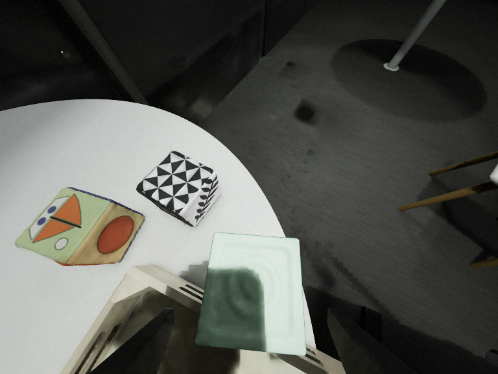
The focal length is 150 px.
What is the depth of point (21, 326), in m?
0.202
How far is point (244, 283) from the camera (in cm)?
8.4
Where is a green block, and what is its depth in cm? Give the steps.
Position in the image: (238, 313)
Opposite edges: (204, 287), (302, 297)
Size in pixels = √((302 - 204)² + (297 - 287)²) = 99 px
Actual size ≈ 5.3 cm
Distance = focal length · actual size / size in pixels = 150 · 5.3 / 99 = 8.0 cm
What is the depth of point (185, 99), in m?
1.108
